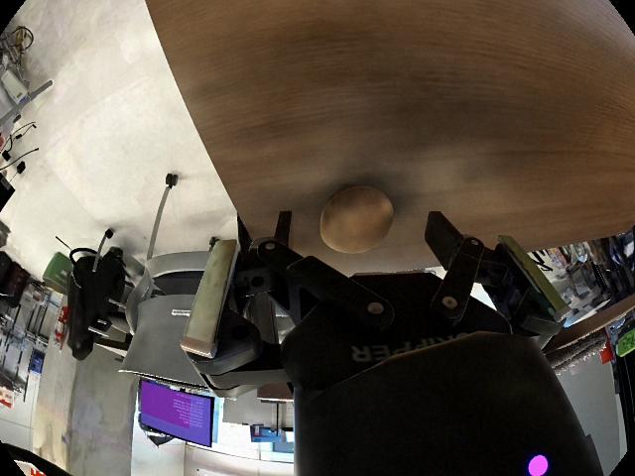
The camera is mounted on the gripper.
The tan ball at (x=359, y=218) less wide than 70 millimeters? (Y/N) Y
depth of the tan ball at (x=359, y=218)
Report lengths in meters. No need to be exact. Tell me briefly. The tan ball at (x=359, y=218) lies at roughly 0.16 meters from the camera.
